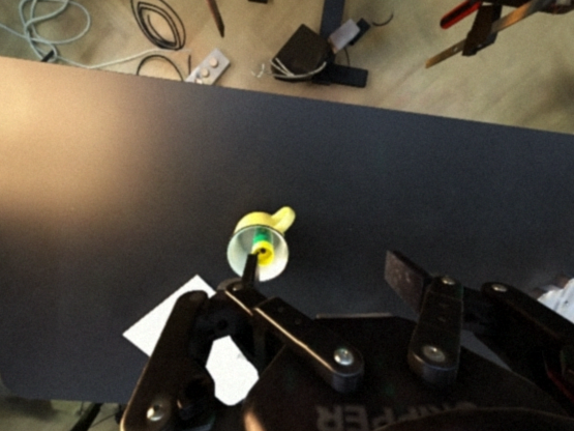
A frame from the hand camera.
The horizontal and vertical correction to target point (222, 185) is 11.7 cm to the left and 1.7 cm up.
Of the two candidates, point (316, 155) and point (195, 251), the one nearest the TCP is point (316, 155).
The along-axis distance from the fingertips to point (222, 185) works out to 24.8 cm.
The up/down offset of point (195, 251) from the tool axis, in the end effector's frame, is 10.6 cm down.
